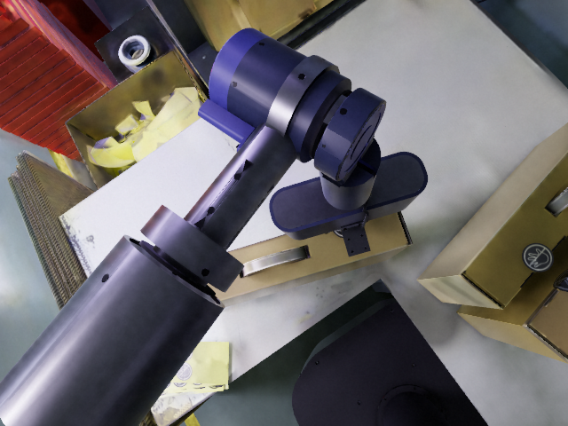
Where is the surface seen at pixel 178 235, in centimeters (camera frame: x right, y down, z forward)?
(-5.4, 1.2, 18.8)

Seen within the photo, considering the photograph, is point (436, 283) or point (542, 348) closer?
point (542, 348)

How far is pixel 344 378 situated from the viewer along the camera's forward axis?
109.5 centimetres

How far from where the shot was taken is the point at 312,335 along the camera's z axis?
152.2 centimetres

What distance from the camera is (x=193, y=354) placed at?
0.844m

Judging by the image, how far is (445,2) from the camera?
3.071 feet

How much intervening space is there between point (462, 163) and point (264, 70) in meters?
0.763

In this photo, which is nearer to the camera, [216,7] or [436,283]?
[436,283]

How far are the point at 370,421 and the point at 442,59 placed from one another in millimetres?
1014

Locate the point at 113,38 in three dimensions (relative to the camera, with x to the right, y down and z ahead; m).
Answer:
(-0.682, -0.696, 1.450)

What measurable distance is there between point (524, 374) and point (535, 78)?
66.7 cm

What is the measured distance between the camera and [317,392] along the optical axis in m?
1.098

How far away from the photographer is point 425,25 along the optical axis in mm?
932

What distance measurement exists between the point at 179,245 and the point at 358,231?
281mm

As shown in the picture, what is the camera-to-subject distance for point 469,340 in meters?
0.770

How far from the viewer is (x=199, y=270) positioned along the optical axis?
7.40 inches

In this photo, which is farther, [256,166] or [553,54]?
[553,54]

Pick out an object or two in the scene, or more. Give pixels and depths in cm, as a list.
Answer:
- brown cardboard box (517, 205): 53.5 cm
- white hollow cylinder (130, 44): 138.0 cm
- round black hand sticker (541, 258): 49.9 cm
- flat carton (38, 249): 96.0 cm
